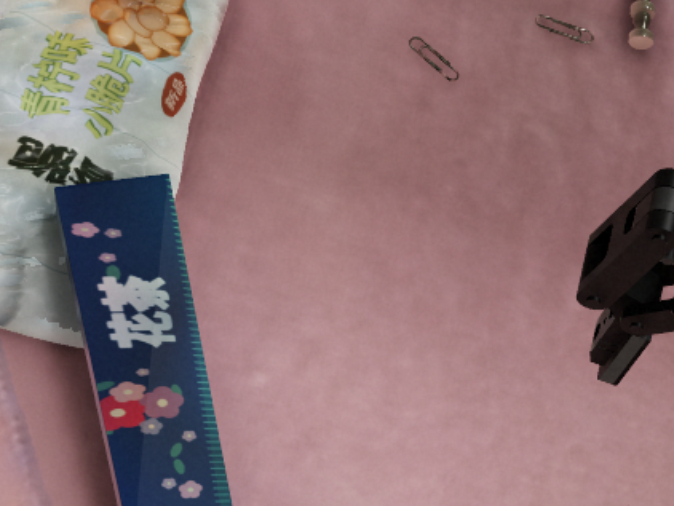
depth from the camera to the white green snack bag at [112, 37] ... 1.83m
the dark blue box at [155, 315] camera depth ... 1.76m
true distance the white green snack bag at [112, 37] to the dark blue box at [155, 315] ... 0.14m
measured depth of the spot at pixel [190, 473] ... 1.74m
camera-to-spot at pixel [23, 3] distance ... 1.83m
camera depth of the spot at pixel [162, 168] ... 1.83m
